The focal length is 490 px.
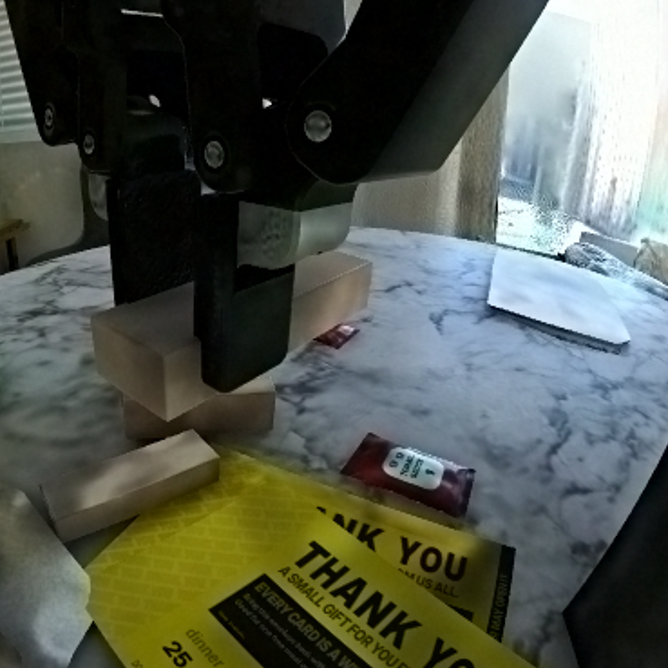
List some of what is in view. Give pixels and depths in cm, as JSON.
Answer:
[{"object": "yellow packet", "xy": [312, 629], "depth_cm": 14.9}, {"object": "yellow envelope", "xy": [475, 571], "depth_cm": 18.2}, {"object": "wooden block", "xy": [162, 343], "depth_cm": 8.3}, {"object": "small dark red packet", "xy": [435, 478], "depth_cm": 22.5}]

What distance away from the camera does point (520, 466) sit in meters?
0.250

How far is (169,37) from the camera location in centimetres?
8.1

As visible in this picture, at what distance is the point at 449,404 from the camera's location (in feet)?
0.970

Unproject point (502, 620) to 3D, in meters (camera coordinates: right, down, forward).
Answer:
(0.071, 0.106, 0.161)

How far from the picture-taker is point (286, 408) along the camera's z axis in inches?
10.64

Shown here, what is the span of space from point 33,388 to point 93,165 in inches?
8.58

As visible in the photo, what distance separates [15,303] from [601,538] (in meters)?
0.440

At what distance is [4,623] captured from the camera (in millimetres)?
117

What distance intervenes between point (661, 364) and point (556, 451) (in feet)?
0.745

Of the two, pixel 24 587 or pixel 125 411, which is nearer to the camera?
pixel 24 587

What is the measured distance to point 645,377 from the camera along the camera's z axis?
1.208 ft

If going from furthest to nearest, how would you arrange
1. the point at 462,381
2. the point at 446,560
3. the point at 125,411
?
the point at 462,381 > the point at 125,411 > the point at 446,560

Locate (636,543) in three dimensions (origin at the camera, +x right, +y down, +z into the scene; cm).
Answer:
(10.6, 6.6, 13.5)

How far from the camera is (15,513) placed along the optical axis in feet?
0.532

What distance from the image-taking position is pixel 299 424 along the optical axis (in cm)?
25.8

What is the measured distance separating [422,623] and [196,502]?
10.6 cm

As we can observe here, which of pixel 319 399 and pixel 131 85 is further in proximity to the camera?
pixel 319 399
